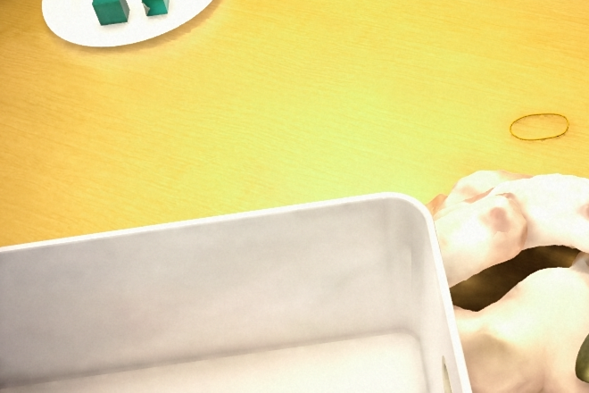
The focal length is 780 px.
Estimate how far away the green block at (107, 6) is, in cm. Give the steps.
Actual size ≈ 4.1 cm
Edges: (93, 9), (128, 4)
Size in the image = sqrt((128 - 93)^2 + (9 - 4)^2) = 35 px
Depth = focal length * actual size / size in the image = 780 * 4.1 / 35 = 91.4 cm
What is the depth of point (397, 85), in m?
0.806
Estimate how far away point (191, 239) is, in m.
0.510
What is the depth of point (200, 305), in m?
0.563
